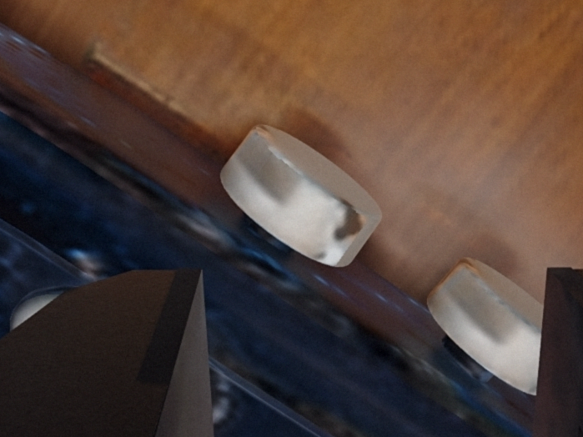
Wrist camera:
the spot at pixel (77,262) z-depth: 13.5 centimeters
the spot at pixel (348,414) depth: 14.3 centimeters
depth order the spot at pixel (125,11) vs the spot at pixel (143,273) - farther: the spot at pixel (125,11)
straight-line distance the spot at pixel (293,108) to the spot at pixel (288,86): 0.5 centimeters
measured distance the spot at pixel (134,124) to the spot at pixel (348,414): 6.8 centimeters
